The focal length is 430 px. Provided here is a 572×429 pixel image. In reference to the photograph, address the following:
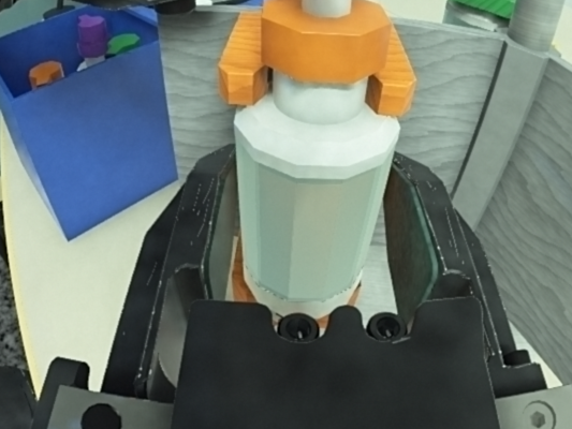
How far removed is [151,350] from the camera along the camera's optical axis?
6.2cm

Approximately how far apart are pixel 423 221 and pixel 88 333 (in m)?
0.221

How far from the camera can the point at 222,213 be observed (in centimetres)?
9.1

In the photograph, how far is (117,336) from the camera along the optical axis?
70 millimetres

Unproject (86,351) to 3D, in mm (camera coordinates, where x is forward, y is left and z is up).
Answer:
(225, 116, -84)

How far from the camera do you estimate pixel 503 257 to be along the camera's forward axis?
0.158 meters

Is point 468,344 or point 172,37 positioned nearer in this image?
point 468,344

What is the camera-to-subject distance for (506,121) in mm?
130

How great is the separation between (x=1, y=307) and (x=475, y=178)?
1.300 m

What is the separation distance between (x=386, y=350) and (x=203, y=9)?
0.365 feet

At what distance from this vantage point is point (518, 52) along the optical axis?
0.368ft

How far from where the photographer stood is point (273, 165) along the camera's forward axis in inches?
3.64

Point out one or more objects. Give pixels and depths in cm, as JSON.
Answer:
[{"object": "pump bottle", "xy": [337, 149], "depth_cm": 8.8}]

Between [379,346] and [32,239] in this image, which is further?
[32,239]

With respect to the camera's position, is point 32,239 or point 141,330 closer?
point 141,330

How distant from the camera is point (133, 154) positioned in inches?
11.04

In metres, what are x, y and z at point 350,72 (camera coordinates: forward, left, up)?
(0.079, -0.013, 0.028)

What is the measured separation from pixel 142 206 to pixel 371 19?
26.3cm
